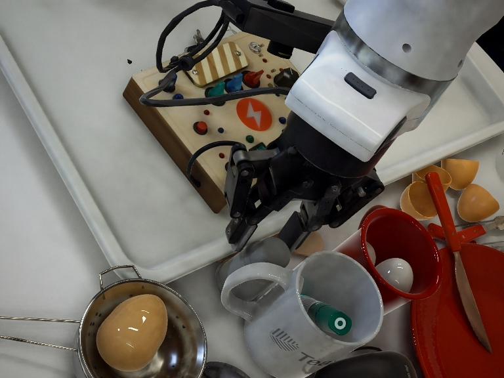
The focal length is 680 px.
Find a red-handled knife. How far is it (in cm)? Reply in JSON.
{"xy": [472, 312], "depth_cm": 72.7}
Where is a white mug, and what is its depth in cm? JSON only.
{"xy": [301, 347], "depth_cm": 53.6}
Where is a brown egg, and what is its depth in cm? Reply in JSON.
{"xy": [140, 317], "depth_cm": 49.7}
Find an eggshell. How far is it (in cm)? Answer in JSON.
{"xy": [470, 205], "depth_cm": 79.6}
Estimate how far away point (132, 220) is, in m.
0.593
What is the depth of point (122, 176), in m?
0.610
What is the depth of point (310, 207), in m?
0.558
